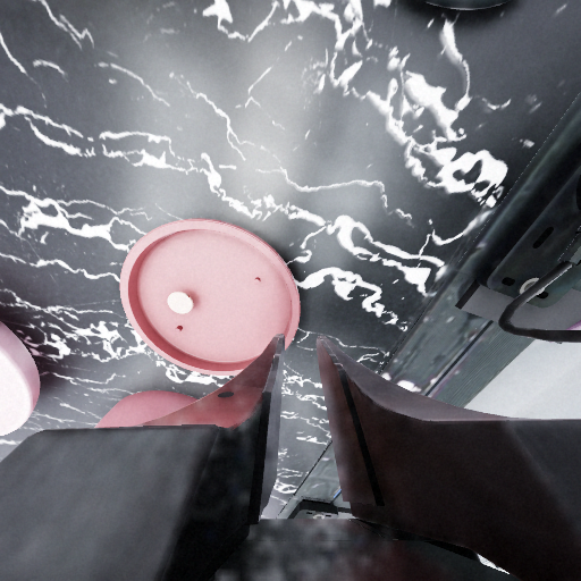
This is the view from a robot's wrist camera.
Question: How far forward must the end effector still travel before its fingertips come level with the spot at <473, 108>?
Answer: around 9.6 cm

Question: Left of the end effector or right of it, where's the spot at <131, 192>?
Answer: left

Question: From this vantage point, how far off is the spot at <131, 192>?
Answer: around 14.0 cm

